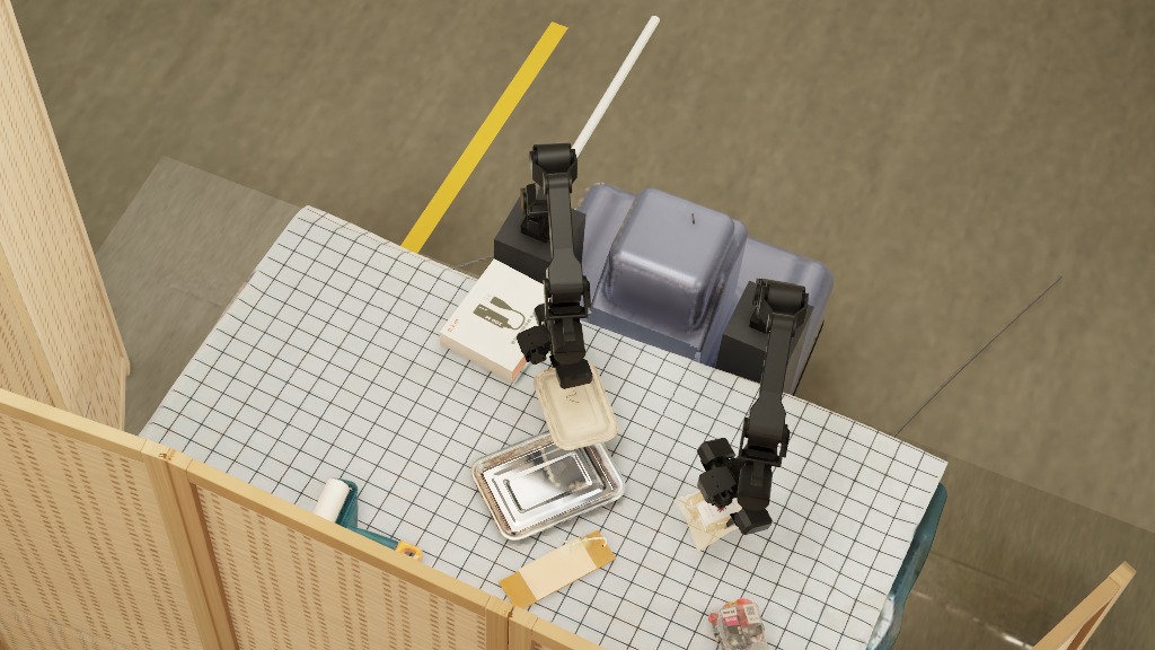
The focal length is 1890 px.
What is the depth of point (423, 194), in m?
4.755
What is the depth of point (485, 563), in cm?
341.6
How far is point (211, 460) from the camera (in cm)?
349.8
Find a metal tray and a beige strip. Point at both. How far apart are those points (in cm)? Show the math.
Metal tray: pixel (508, 477), depth ~ 350.7 cm
Beige strip: pixel (580, 554), depth ~ 342.9 cm
Offset across the image ~ 18.9 cm
Depth offset = 350.7 - 342.9 = 7.8 cm
Straight-line distance = sqrt(offset across the image**2 + depth offset**2) = sqrt(18.9**2 + 7.8**2) = 20.4 cm
